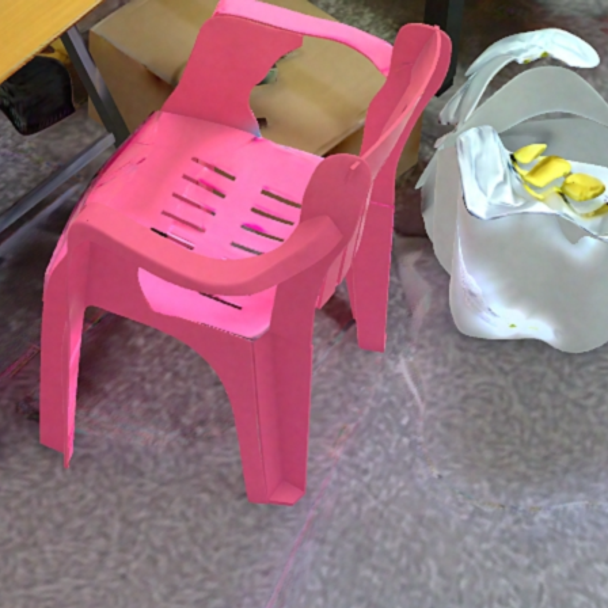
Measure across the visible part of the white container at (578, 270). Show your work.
Physical span: about 44.0 cm
Opposite edges: (489, 339), (596, 53)
Apparent span = sqrt((596 - 489)^2 + (339 - 53)^2) = 305 px
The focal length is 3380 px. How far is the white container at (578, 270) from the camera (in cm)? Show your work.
Depth = focal length * physical span / apparent span = 3380 * 44.0 / 305 = 487.6 cm
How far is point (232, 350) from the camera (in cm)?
446.7
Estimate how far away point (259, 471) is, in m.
4.614
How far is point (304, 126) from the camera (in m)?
4.915
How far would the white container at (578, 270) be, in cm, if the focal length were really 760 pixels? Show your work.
Depth = focal length * physical span / apparent span = 760 * 44.0 / 305 = 109.6 cm
